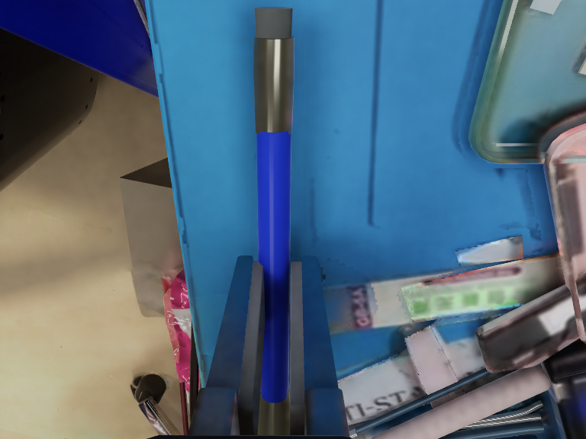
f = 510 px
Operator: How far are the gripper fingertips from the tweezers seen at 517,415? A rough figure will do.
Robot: 12 cm
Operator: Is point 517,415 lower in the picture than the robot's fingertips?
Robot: yes
